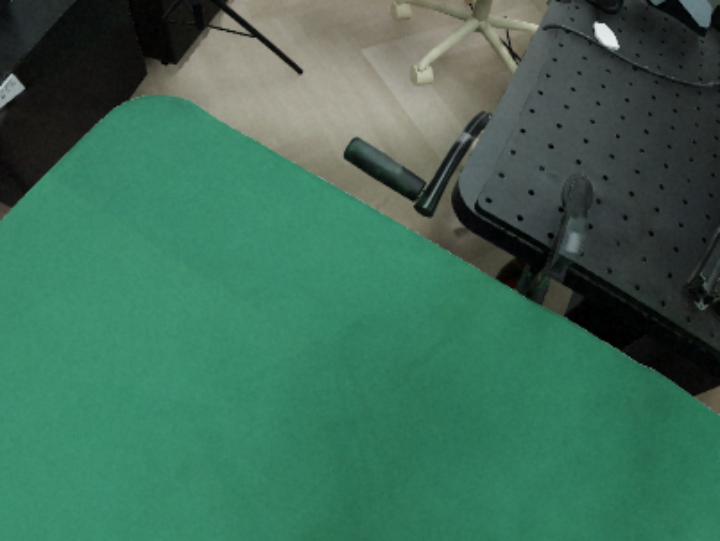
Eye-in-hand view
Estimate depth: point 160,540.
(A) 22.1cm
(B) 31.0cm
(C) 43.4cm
B
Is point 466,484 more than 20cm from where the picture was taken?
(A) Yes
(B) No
A
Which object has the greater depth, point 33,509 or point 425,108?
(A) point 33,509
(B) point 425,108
B
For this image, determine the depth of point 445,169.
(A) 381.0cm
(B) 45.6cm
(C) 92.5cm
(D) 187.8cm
B
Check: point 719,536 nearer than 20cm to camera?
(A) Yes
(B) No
B
